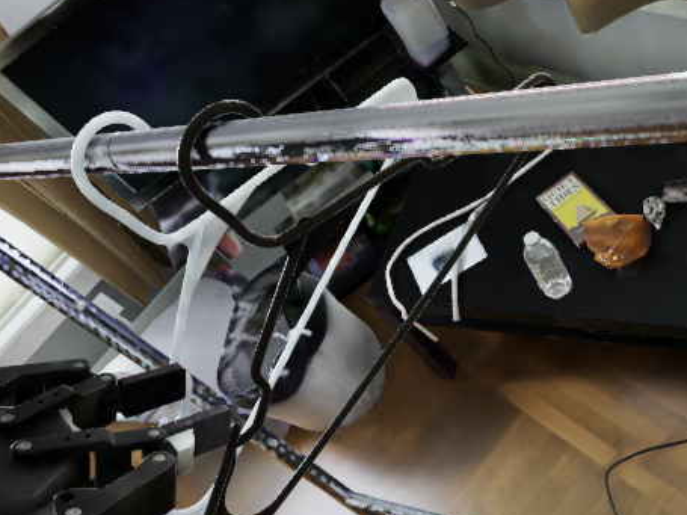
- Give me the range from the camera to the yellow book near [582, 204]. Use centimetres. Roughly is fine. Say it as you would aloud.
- One hundred seventy centimetres.
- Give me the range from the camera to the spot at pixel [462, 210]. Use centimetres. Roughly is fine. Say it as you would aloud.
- One hundred eighty-eight centimetres.
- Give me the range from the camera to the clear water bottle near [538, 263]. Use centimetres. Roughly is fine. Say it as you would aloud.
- One hundred fifty-two centimetres.
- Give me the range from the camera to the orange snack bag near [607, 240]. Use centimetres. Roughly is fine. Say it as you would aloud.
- One hundred fifty-five centimetres.
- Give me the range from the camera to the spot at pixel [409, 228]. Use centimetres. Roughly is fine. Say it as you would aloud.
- One hundred ninety-five centimetres.
